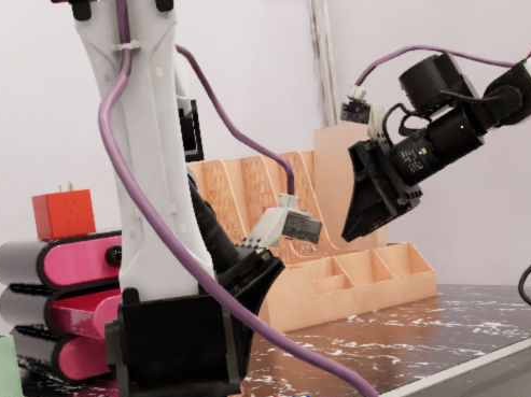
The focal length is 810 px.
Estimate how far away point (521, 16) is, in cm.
137.7
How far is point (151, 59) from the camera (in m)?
0.509
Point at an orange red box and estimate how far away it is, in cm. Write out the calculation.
Position in the image: (72, 222)
Edges: (34, 213), (92, 204)
Size in pixels = sqrt((92 - 34)^2 + (213 - 204)^2) = 59 px
Real size: about 7.8 cm
Distance = focal length * real size / size in pixels = 810 * 7.8 / 59 = 107.1 cm
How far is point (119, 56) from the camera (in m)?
0.505
